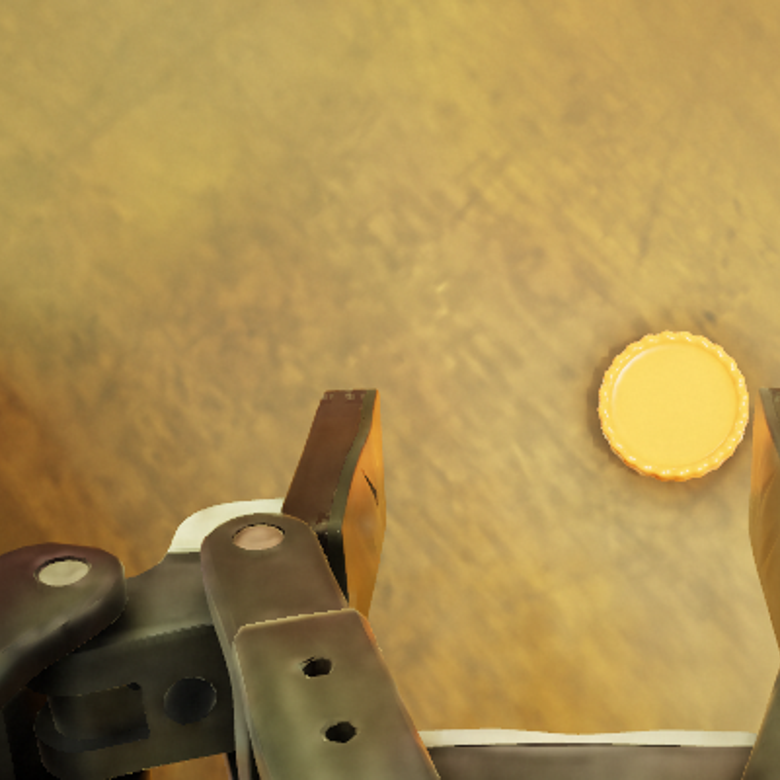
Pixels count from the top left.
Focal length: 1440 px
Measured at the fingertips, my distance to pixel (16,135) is 21.0 cm.
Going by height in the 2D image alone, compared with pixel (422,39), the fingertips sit lower.
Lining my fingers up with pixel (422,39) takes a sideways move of 3.1 cm left.
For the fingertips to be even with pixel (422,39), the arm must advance 16.8 cm.
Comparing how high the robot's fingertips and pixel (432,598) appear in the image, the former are higher.
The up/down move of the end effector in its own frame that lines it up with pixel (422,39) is 2.4 cm up.
